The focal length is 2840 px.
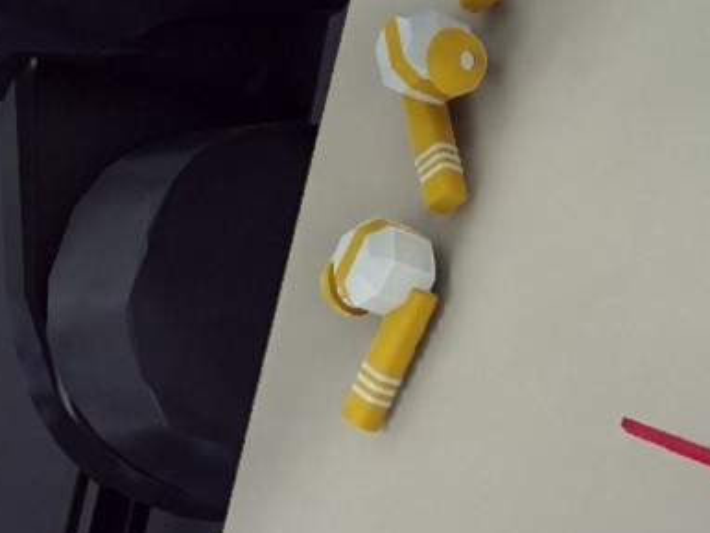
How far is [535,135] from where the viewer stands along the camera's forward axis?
1.421ft

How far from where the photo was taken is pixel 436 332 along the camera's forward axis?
43.8 cm

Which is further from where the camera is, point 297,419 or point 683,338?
point 297,419

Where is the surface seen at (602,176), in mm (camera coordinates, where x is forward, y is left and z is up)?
(419, -37, 13)

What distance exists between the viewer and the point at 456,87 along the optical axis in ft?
1.438

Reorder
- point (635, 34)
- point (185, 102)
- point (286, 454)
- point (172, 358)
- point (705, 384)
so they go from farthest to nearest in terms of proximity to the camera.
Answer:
point (185, 102) > point (172, 358) > point (286, 454) > point (635, 34) > point (705, 384)

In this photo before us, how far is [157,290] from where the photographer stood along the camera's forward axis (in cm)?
65.0

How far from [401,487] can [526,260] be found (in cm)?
4.0

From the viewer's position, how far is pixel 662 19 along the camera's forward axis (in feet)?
1.371

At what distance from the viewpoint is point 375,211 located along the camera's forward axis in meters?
0.459

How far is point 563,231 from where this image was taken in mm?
422

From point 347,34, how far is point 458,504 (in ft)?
0.310

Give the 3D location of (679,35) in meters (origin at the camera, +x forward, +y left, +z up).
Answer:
(0.414, -0.047, 0.034)

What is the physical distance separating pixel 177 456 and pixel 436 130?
23.2 centimetres

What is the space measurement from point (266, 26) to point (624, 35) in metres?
0.275

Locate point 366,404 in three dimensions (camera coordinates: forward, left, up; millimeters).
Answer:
(438, -2, -21)

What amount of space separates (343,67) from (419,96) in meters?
0.035

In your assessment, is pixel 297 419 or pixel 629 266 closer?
pixel 629 266

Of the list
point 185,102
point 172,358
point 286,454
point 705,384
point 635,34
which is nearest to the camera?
point 705,384

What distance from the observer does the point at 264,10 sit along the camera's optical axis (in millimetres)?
688

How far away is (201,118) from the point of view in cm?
69.8

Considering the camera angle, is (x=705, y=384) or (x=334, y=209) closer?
(x=705, y=384)

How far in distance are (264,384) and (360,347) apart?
24 millimetres
